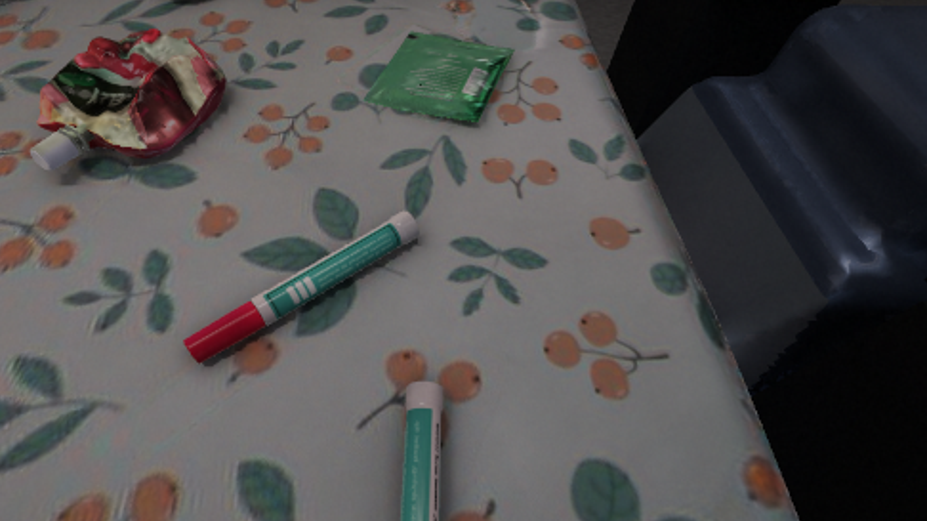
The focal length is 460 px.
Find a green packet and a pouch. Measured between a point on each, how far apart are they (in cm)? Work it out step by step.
Green packet: at (451, 63), depth ≈ 35.0 cm
Pouch: at (121, 111), depth ≈ 29.3 cm
Difference in the image plane ≈ 22.6 cm
Depth difference = 35.0 − 29.3 = 5.7 cm
Straight-line distance = √(difference in the image plane² + depth difference²) = √(22.6² + 5.7²) = 23.3 cm
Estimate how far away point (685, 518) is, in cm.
19.8
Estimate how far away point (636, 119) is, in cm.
57.3
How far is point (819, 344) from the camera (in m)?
0.39
